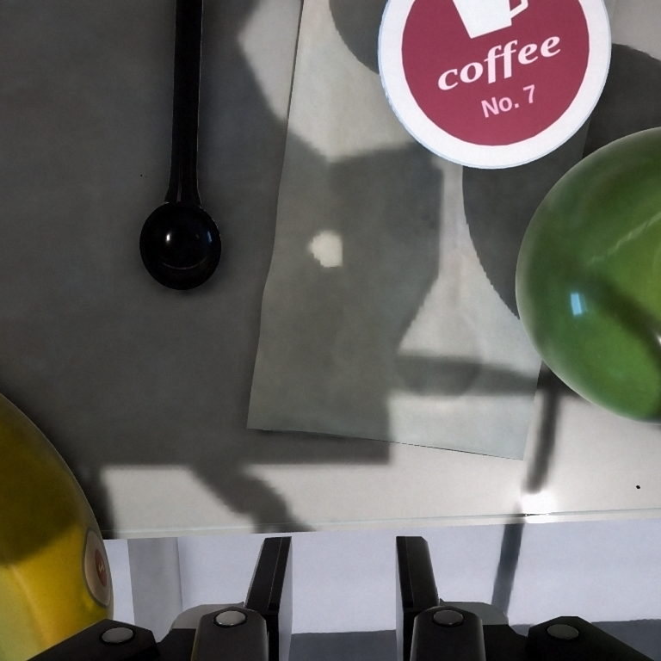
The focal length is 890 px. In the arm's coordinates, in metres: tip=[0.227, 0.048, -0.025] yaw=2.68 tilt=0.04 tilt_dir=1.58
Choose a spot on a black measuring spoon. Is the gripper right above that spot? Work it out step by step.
Black measuring spoon: at (183, 232)
Where the gripper would land: (343, 477)
Offset right in the image ≈ -0.042 m
Offset up in the image ≈ 0.072 m
Image right, in the arm's axes = (cos(yaw), sin(yaw)) = (cos(2.68), sin(2.68)) = (-0.895, 0.445)
Image up, in the arm's axes = (-sin(yaw), cos(yaw)) = (-0.445, -0.895)
Move = offset right × image right + offset up × image up = -0.042 × (-0.895, 0.445) + 0.072 × (-0.445, -0.895) = (0.006, -0.083) m
Goal = tip + move = (0.227, 0.048) + (0.006, -0.083) = (0.233, -0.035) m
Distance to move = √(0.006² + (-0.083)²) = 0.083 m
Lined up (within 0.02 m)? 0.083 ≥ 0.02, so no
